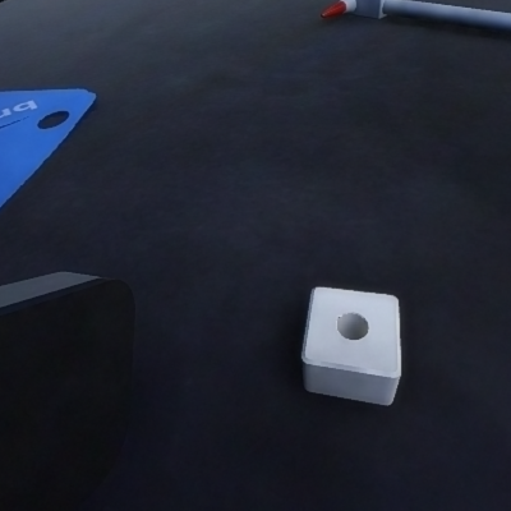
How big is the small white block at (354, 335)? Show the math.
Real span ≈ 2.0 cm
Edge pixels: (345, 398), (362, 291)
Span in the image = √((362 − 345)² + (398 − 291)²) = 108 px
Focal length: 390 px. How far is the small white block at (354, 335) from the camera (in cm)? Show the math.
Depth = focal length × real span ÷ span in the image = 390 × 2.0 ÷ 108 = 7.2 cm
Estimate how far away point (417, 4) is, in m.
0.217
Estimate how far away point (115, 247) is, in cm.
11.0
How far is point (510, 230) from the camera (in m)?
0.100
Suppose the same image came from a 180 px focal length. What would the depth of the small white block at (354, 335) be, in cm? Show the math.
Depth = focal length × real span ÷ span in the image = 180 × 2.0 ÷ 108 = 3.3 cm
